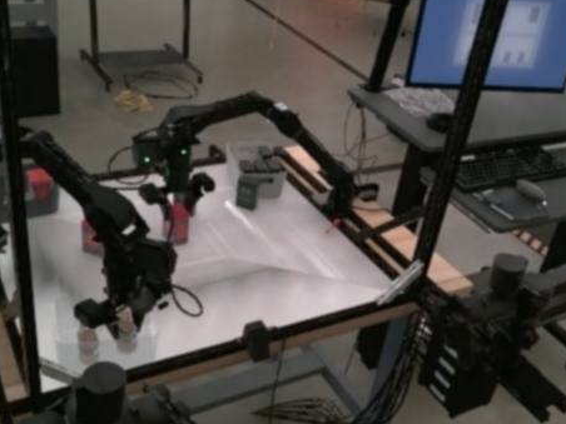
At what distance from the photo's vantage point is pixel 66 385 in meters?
1.210

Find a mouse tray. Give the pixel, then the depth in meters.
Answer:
(511, 196), 1.920 meters

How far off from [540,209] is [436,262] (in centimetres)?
36.3

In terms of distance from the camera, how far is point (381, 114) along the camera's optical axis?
2.128 metres

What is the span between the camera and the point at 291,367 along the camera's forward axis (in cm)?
214.9

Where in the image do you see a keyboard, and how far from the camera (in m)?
[510, 161], 2.062 m

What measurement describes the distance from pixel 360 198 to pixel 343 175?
18.8cm

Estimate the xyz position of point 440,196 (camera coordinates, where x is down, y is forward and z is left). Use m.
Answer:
(-0.032, 1.459, -0.332)

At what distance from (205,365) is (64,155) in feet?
1.621

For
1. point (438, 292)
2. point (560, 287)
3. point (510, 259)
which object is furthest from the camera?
point (438, 292)

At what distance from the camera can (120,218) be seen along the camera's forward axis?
3.763ft

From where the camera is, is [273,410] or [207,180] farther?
[273,410]

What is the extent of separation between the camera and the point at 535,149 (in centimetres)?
218.0

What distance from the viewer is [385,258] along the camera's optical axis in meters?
1.727

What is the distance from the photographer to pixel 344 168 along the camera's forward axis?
1774 mm

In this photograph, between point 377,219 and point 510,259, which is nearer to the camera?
point 510,259

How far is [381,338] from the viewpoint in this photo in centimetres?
239.5

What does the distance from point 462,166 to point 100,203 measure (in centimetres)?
118.6

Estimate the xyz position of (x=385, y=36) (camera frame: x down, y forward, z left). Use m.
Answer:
(-0.552, 2.169, -0.321)
